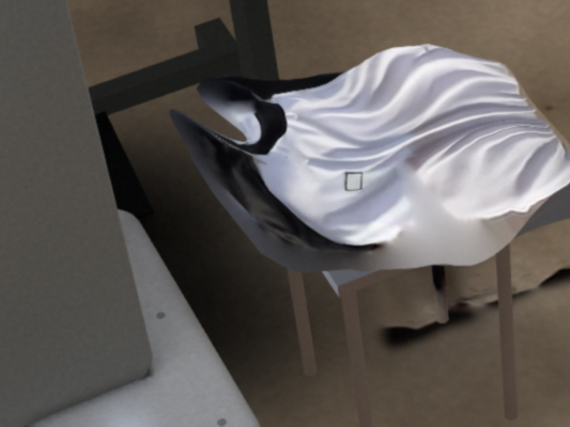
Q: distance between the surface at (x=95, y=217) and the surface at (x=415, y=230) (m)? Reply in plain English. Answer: roughly 0.4 metres
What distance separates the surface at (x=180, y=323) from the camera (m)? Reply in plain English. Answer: Approximately 2.4 metres.
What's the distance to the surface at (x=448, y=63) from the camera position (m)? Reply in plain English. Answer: About 2.4 metres.
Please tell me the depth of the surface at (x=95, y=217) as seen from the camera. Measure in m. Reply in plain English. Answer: 2.1 metres.
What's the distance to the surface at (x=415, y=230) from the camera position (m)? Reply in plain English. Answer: About 2.2 metres from the camera.
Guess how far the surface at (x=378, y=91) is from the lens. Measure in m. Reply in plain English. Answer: It's 2.4 metres away.
